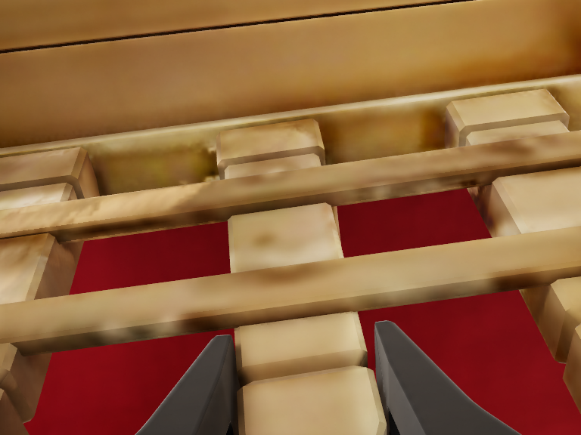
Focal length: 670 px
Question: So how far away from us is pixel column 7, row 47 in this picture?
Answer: It's 17.0 centimetres away.

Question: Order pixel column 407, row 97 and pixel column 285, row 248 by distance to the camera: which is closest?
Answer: That would be pixel column 285, row 248.

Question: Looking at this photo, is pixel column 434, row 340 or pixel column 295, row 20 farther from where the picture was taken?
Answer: Pixel column 434, row 340.

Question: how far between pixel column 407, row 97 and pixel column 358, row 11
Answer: About 2.6 centimetres.

